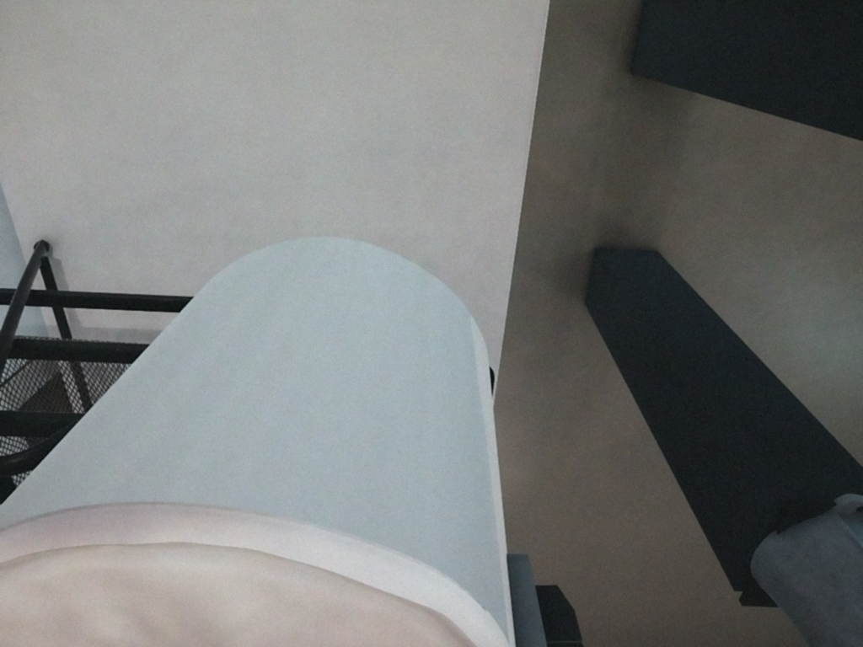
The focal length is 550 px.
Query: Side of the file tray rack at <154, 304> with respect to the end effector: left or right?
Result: left
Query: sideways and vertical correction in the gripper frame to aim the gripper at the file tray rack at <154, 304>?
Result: 189 mm to the left / 71 mm down
